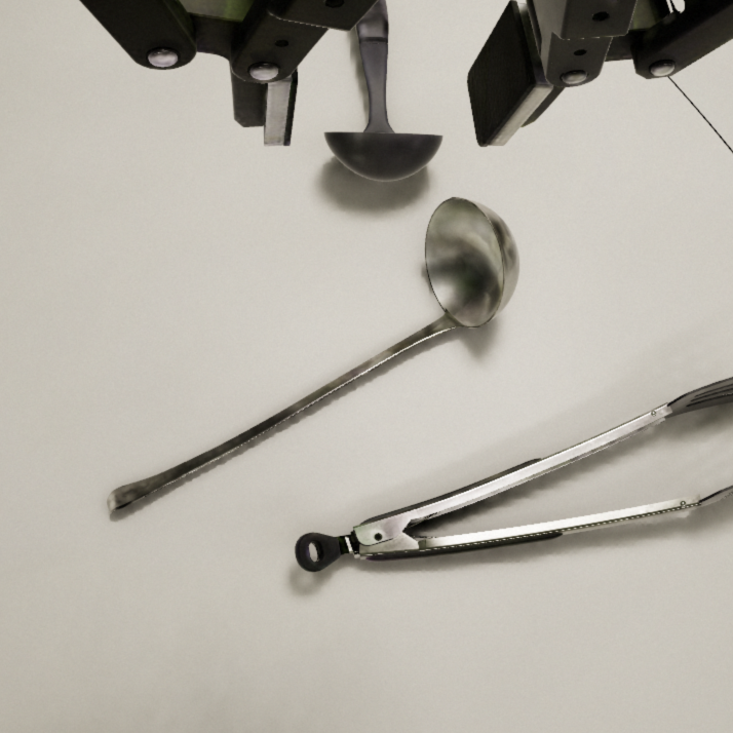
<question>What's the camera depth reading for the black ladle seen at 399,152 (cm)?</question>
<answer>47.4</answer>
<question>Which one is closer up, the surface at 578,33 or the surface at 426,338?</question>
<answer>surface at 578,33</answer>
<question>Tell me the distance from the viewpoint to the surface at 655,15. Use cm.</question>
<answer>11.1</answer>
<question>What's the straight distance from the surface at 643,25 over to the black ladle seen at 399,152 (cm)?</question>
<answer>37.6</answer>
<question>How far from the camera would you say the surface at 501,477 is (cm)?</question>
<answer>40.6</answer>
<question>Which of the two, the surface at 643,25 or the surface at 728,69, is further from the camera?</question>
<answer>surface at 728,69</answer>
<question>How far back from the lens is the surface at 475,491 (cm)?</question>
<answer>40.4</answer>
